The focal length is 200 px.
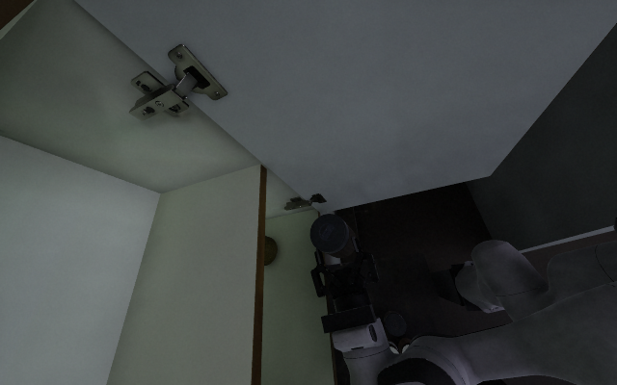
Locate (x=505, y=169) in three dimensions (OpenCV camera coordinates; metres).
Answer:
(1.201, -0.138, 1.212)

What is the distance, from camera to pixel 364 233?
6.486 ft

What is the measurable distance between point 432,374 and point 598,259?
38.2cm

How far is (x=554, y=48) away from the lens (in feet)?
0.74

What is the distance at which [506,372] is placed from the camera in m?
0.31

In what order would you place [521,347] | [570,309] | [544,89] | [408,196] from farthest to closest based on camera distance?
[408,196], [521,347], [544,89], [570,309]

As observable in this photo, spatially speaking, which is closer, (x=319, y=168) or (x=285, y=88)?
(x=285, y=88)

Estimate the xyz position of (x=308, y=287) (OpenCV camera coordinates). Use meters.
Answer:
(-0.001, 0.259, 0.542)

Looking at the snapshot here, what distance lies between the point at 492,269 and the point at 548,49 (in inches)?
19.99

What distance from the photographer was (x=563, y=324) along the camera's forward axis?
23.5 cm

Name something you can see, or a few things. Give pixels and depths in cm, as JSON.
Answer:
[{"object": "jar", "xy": [349, 248], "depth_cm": 47.8}]

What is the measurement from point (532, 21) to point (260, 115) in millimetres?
307

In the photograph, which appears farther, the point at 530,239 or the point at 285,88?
the point at 530,239

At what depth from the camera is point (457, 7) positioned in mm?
184

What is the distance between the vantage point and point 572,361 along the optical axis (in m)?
0.23

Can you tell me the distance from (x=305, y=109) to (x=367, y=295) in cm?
36.8

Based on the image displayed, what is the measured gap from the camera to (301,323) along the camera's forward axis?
51.3 cm

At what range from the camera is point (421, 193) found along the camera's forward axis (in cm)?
191.0
